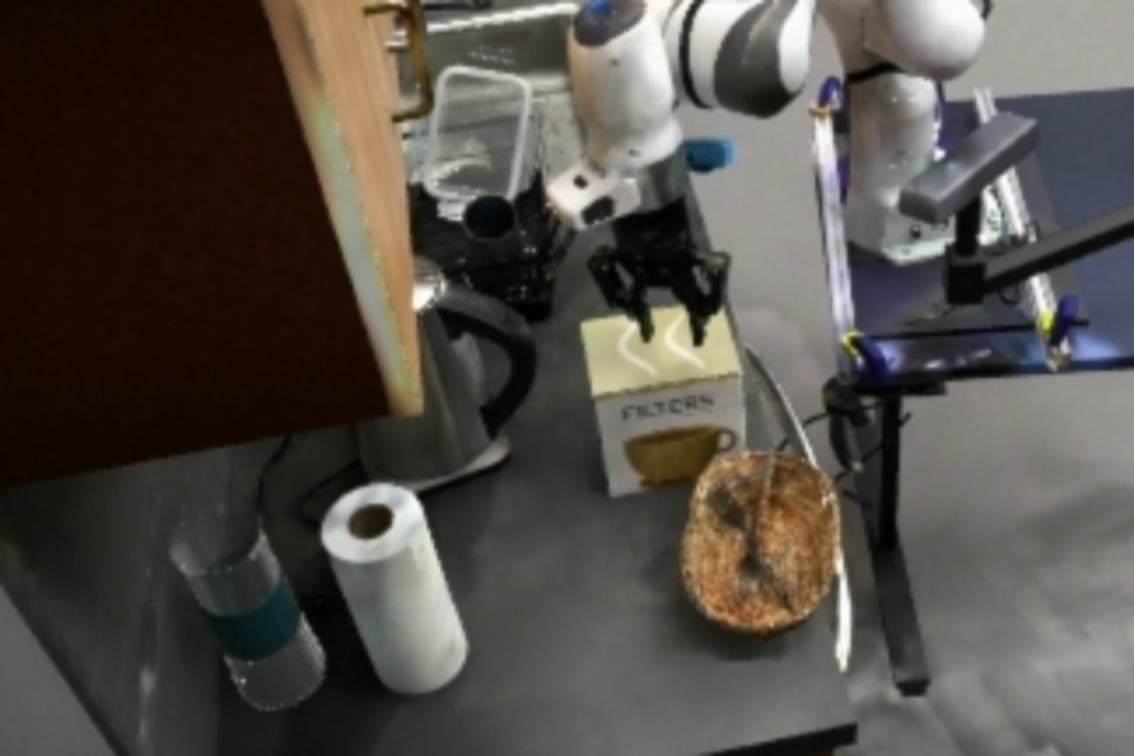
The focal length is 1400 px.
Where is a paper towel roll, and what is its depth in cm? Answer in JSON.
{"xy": [428, 652], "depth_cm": 134.4}
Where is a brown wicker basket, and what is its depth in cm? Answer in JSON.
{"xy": [817, 484], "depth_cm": 146.8}
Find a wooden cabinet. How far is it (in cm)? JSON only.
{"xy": [327, 19], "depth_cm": 82.6}
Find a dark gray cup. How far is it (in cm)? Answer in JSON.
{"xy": [488, 229], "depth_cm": 170.4}
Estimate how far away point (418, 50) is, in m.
1.08
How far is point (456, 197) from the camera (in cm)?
186.1
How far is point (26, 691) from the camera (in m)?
1.04
